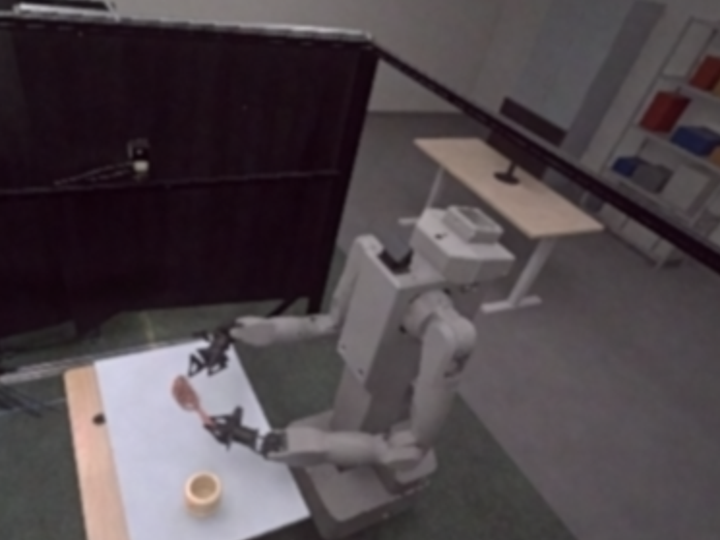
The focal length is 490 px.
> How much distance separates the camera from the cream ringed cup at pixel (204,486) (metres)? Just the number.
1.34
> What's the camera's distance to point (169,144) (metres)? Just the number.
2.16
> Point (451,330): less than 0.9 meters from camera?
Nope.
